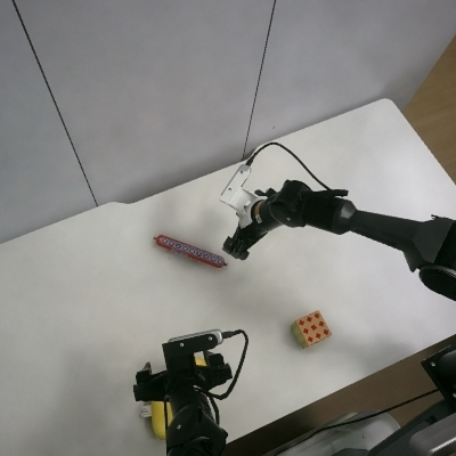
[request] What's the depth of the patterned cube in this frame, in cm? Digits only.
[reply] 94.5
[request] How wide does the hand have to open to take the patterned cube, in cm? Digits only.
[reply] 7.0
[request] distance the red wrapped sausage stick @ (x=203, y=255) and the patterned cube @ (x=310, y=327)
Report lengths in cm. Digits only.
[reply] 27.6
[request] How far is the red wrapped sausage stick from where the picture was taken, in cm? Digits only.
[reply] 103.9
